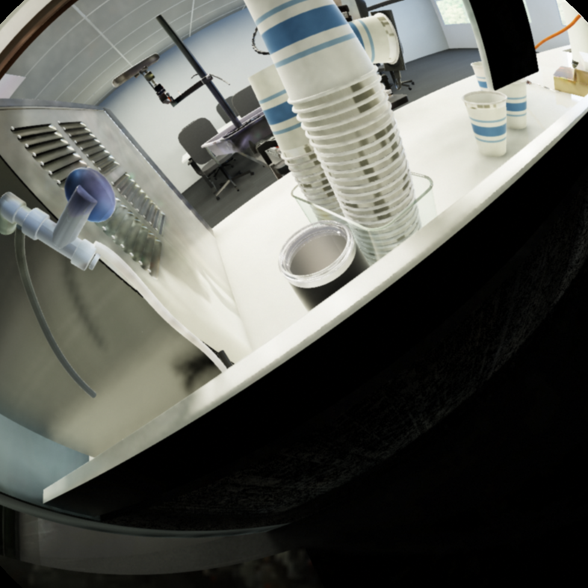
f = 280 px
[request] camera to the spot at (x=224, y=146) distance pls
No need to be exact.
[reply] Approx. 112 cm
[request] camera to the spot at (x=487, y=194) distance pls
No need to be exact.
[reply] Approx. 21 cm
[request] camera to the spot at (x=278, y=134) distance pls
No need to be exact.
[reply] Approx. 29 cm
